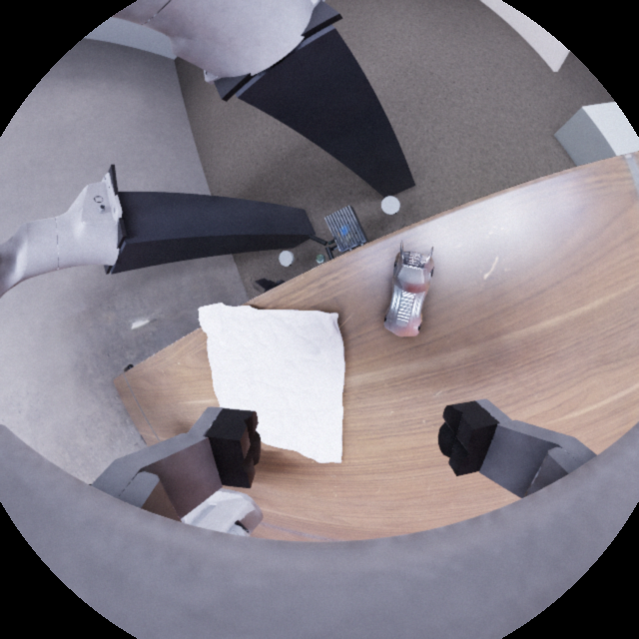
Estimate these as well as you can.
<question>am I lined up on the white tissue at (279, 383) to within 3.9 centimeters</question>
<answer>no</answer>
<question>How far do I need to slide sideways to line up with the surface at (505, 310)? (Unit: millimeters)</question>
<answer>right 136 millimeters</answer>
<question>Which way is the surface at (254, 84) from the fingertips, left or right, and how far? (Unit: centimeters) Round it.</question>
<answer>left 9 centimeters</answer>
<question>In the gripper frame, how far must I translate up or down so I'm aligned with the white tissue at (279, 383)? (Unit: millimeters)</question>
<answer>down 77 millimeters</answer>
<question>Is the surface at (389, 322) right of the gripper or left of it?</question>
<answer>right</answer>
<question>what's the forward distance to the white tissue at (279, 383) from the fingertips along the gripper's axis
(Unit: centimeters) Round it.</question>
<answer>19 centimeters</answer>
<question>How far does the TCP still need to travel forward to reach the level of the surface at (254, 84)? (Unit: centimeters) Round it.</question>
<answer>18 centimeters</answer>
